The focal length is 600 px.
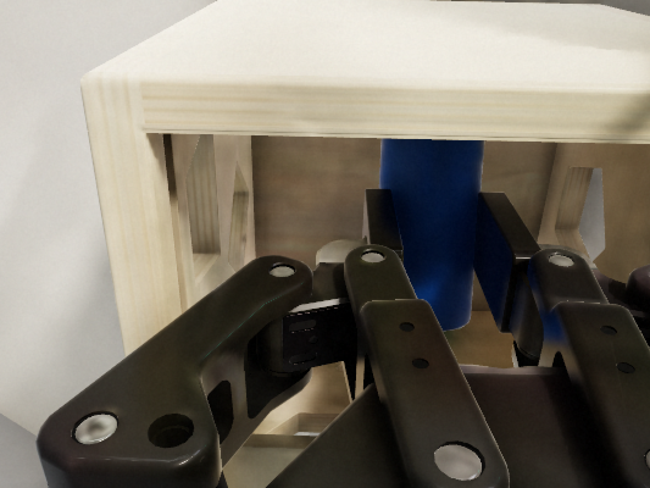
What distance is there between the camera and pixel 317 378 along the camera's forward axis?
8.95 inches

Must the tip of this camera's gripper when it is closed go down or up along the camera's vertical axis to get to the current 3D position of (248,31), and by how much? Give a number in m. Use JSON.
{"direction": "up", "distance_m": 0.043}

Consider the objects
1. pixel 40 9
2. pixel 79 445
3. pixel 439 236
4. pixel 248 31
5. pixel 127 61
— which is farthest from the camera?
pixel 40 9

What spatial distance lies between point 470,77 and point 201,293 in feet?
0.271

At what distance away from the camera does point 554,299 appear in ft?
0.357

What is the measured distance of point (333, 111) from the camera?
95 millimetres

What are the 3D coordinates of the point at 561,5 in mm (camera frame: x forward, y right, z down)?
(211, 84, -84)

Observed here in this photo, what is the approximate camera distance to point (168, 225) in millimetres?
113

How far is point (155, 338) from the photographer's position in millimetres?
97

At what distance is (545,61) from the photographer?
0.359 ft

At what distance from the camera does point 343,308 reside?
0.387ft

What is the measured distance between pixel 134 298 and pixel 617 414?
8.2cm

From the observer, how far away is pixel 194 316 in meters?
0.103

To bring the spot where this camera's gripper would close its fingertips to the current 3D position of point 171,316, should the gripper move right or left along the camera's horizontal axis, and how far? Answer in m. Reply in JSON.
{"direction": "left", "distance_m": 0.059}

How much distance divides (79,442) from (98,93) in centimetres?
5.2

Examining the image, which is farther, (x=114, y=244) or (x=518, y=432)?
(x=114, y=244)

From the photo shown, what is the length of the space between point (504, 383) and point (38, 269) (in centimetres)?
23.8

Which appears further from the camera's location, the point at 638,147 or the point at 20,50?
the point at 20,50

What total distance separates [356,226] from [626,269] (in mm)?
107

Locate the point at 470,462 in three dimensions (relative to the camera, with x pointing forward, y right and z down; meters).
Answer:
(0.070, 0.017, 0.026)

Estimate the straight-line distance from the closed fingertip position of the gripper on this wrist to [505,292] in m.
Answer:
0.038

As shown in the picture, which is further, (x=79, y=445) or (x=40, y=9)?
(x=40, y=9)

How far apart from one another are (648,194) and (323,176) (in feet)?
0.389

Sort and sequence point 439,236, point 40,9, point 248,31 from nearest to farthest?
point 248,31
point 439,236
point 40,9

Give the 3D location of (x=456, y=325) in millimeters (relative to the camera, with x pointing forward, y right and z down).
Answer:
(165, 37, 22)

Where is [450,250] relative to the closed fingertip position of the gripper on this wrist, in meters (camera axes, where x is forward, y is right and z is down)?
(-0.008, 0.004, 0.008)

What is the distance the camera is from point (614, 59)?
0.113 meters
